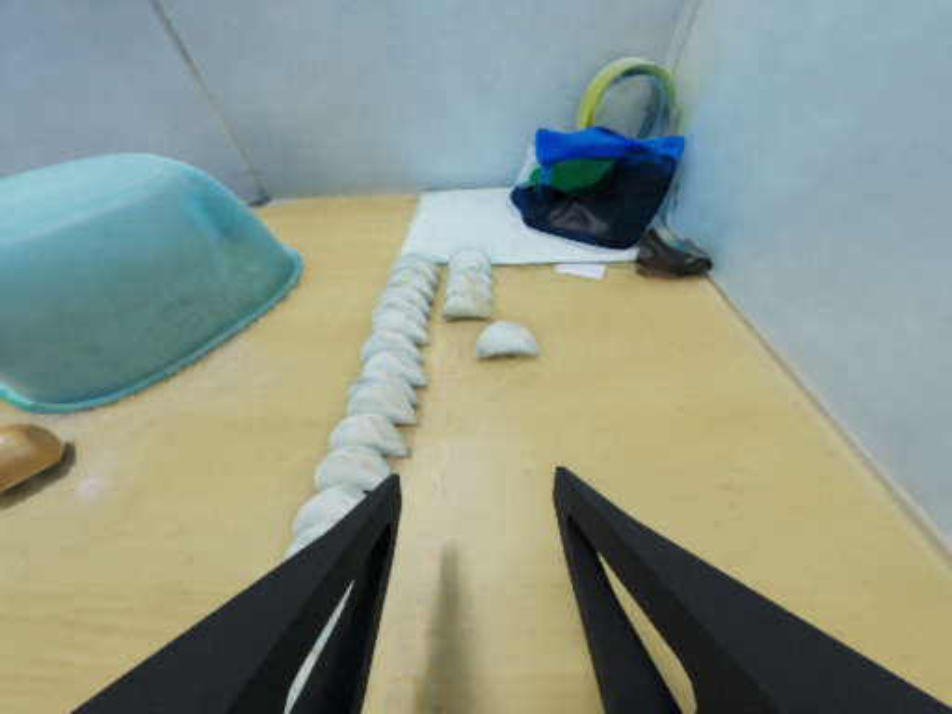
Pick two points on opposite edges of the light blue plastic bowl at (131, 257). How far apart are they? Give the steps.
Real size ≈ 18.0 cm
Edges: (151, 154), (151, 384)
Size in the image = 384 − 154 = 230 px
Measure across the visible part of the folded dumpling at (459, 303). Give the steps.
Real size ≈ 3.6 cm
Edges: (444, 304), (488, 302)
Size in the image = √((488 − 444)² + (304 − 302)²) = 44 px
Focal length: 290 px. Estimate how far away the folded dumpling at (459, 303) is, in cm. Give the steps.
Depth = focal length × real size / size in the image = 290 × 3.6 / 44 = 23.7 cm
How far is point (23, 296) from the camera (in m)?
0.163
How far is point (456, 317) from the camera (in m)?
0.239
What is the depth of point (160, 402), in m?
0.201
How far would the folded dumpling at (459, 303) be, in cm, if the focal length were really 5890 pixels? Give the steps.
Depth = focal length × real size / size in the image = 5890 × 3.6 / 44 = 481.9 cm
